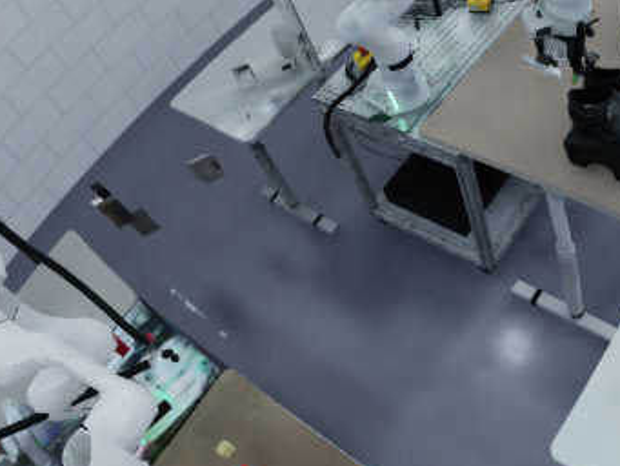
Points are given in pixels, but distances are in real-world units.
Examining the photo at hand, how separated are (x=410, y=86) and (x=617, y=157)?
27.45 inches

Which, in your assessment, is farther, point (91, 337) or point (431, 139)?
point (431, 139)

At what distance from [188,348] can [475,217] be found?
3.193 ft

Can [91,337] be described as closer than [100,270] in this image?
Yes

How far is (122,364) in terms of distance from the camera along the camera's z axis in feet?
5.173

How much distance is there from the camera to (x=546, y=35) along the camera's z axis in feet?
3.160

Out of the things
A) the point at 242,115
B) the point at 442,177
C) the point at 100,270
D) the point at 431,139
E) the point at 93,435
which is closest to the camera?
the point at 93,435

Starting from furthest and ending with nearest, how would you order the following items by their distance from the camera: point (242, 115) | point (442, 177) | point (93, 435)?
point (442, 177) > point (242, 115) > point (93, 435)

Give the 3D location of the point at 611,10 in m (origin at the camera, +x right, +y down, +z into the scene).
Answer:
(0.885, -0.681, 1.480)

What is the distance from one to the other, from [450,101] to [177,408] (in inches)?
42.38

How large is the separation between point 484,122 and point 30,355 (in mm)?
1161

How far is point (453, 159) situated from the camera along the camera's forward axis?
1.593 meters

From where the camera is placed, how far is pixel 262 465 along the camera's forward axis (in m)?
1.222

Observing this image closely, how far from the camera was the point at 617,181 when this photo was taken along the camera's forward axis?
1.170 m

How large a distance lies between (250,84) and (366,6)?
783 mm

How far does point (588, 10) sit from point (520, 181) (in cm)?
133.8

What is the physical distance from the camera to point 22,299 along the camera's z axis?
1.934 meters

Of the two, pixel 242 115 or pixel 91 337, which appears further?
pixel 242 115

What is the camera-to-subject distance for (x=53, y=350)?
0.884 m

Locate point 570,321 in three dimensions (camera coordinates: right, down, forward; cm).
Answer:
(92.1, 32.1, 190.4)

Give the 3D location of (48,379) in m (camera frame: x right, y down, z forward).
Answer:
(-0.576, 0.310, 1.150)

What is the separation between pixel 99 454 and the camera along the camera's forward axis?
2.564 feet

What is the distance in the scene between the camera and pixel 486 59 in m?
1.544
